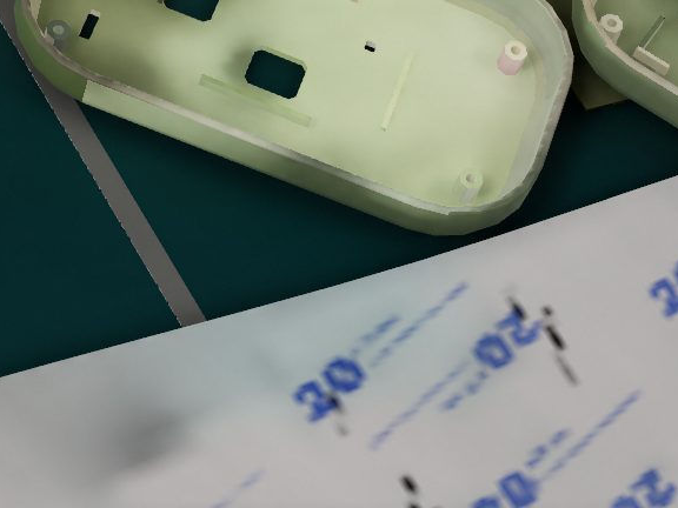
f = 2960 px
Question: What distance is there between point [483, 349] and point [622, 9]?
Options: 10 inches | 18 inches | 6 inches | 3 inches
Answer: 3 inches

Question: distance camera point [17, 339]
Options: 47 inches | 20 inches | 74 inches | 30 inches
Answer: 20 inches

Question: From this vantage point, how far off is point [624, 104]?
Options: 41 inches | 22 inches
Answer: 22 inches

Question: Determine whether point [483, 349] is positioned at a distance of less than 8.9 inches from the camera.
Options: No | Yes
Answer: No

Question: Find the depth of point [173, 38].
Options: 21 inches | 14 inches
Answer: 21 inches

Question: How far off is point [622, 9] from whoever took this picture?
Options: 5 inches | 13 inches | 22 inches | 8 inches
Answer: 22 inches

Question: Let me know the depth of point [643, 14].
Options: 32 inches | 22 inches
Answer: 22 inches

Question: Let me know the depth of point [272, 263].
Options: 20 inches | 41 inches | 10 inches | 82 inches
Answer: 20 inches

